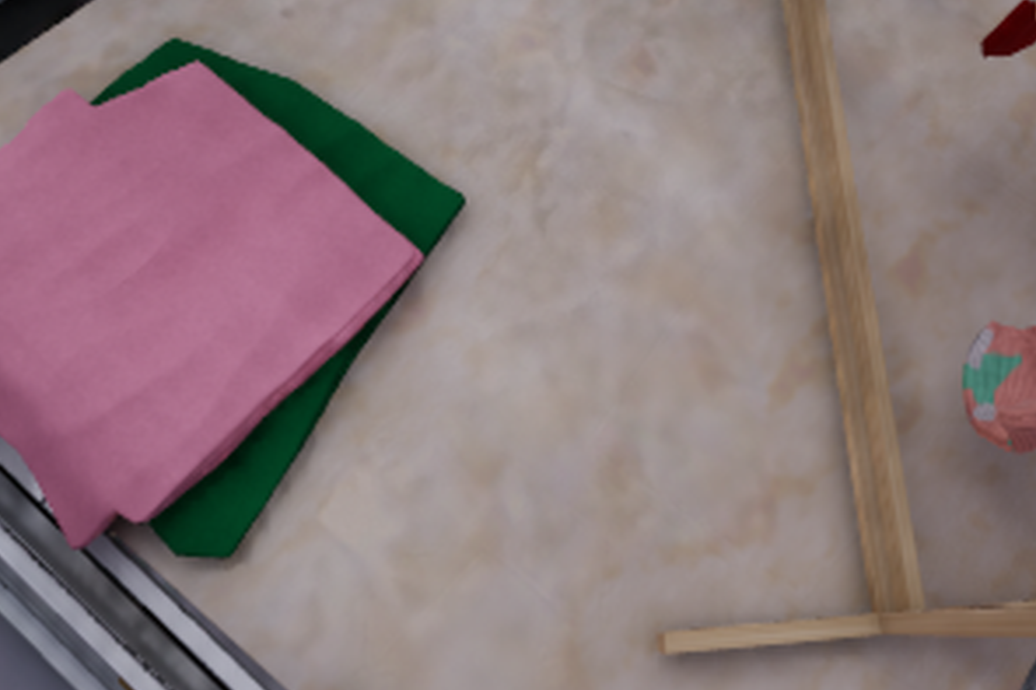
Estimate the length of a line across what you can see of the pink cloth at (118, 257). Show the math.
Physical size ≈ 21.4 cm
Opposite edges: (14, 138), (261, 418)
Apparent size = √((261 − 14)² + (418 − 138)²) = 373 px
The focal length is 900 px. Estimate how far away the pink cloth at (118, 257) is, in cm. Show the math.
Depth = focal length × physical size / apparent size = 900 × 21.4 / 373 = 51.6 cm
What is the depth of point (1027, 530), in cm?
56.6
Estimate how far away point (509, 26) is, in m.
0.62
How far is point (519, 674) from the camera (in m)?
0.49
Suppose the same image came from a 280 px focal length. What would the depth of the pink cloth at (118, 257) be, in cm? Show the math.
Depth = focal length × physical size / apparent size = 280 × 21.4 / 373 = 16.1 cm
